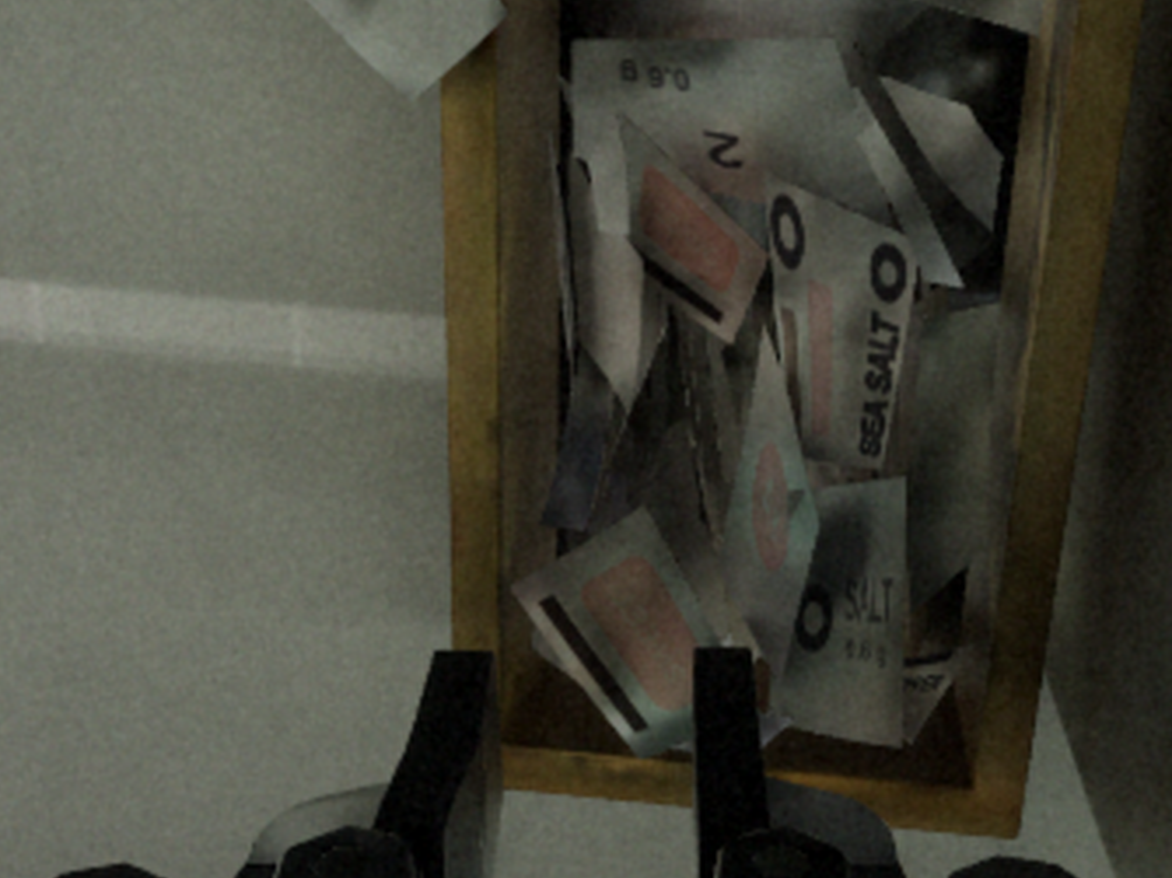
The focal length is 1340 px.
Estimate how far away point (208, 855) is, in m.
0.30
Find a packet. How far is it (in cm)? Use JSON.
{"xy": [603, 585], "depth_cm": 19.9}
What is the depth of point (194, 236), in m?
0.25
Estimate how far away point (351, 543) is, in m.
0.27
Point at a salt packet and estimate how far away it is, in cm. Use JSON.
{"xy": [834, 386], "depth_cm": 19.3}
